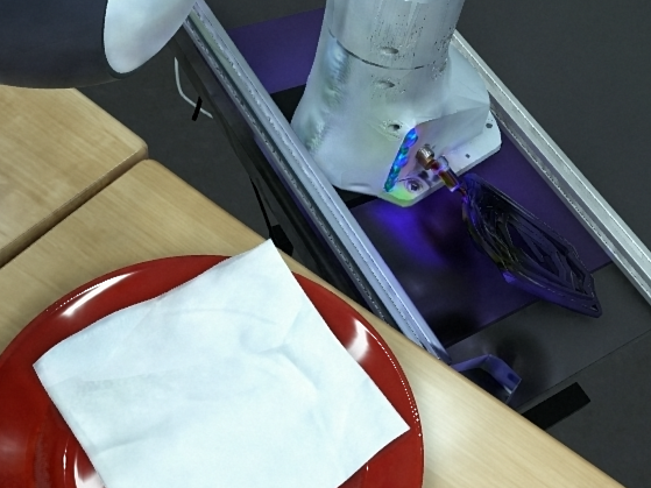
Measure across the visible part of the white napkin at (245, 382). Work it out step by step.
Actual span ~ 16.2 cm
Opposite edges: (102, 482), (327, 325)
Span in the image = sqrt((327 - 102)**2 + (482 - 325)**2) = 274 px
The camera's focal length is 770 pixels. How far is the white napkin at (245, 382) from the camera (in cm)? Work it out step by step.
Depth = focal length * actual span / span in the image = 770 * 16.2 / 274 = 45.5 cm
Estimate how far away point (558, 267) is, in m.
0.756
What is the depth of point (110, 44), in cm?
21.6
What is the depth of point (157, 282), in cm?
49.7
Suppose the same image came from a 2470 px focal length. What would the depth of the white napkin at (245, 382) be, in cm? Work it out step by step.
Depth = focal length * actual span / span in the image = 2470 * 16.2 / 274 = 146.0 cm
